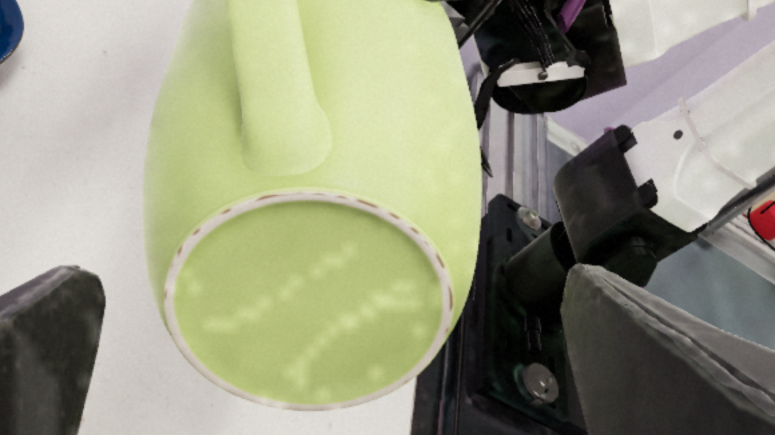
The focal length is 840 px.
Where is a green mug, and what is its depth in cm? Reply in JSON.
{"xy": [267, 135], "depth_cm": 14.4}
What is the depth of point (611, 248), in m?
0.535
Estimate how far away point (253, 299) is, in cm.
16.0
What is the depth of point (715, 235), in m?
0.933
